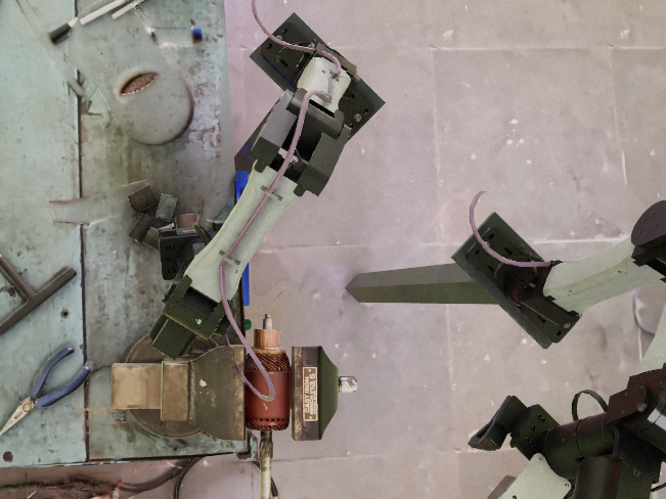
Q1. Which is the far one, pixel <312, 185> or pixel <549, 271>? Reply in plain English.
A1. pixel <549, 271>

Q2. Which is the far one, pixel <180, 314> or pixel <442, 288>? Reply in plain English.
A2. pixel <442, 288>

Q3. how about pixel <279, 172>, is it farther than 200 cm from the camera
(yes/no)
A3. No

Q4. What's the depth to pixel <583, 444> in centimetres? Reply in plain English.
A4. Somewhere near 98.6 cm.

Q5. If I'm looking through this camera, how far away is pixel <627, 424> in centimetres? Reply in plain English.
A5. Pixel <627, 424> sits about 92.0 cm away.

